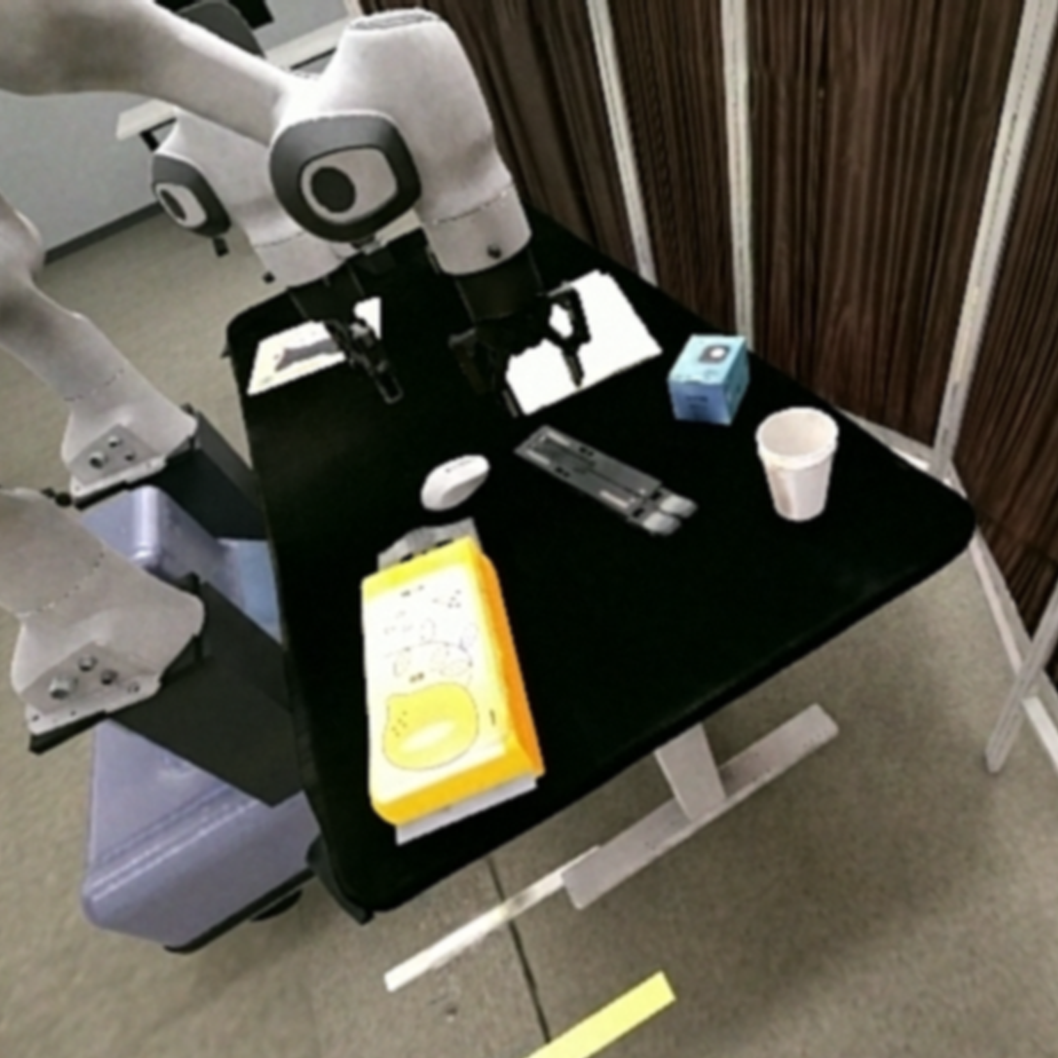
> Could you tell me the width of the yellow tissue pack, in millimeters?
Approximately 142 millimeters.
